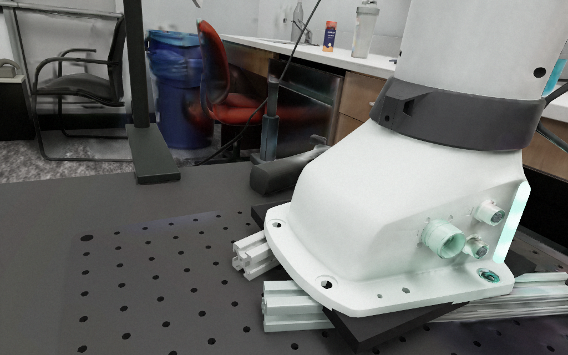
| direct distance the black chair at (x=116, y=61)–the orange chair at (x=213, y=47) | 73 centimeters |
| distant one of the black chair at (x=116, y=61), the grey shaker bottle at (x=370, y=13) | The black chair |
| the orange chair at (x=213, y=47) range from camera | 172 centimeters |
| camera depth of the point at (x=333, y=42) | 157 centimeters |
